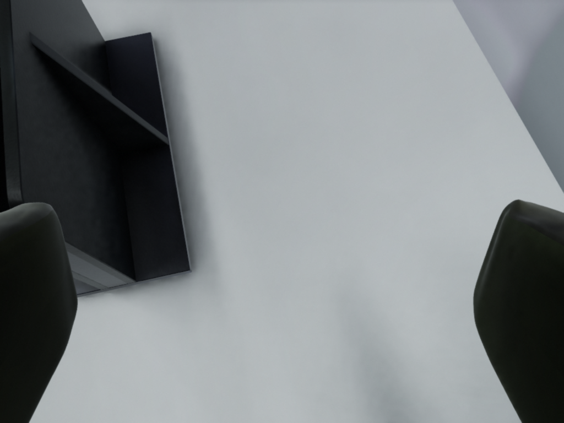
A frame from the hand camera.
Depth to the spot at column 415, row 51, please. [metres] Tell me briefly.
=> Maybe 0.316 meters.
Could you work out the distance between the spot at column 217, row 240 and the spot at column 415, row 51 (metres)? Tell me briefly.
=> I'd say 0.173 meters.
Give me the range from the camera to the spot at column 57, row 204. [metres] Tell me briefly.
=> Around 0.185 meters.
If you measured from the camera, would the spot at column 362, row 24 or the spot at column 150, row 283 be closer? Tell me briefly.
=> The spot at column 150, row 283 is closer.
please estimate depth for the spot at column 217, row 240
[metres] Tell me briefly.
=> Maybe 0.281 meters.
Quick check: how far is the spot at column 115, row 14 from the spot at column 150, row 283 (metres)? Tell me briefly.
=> I'd say 0.183 meters.
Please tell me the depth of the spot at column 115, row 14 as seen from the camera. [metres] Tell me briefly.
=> The spot at column 115, row 14 sits about 0.330 meters away.
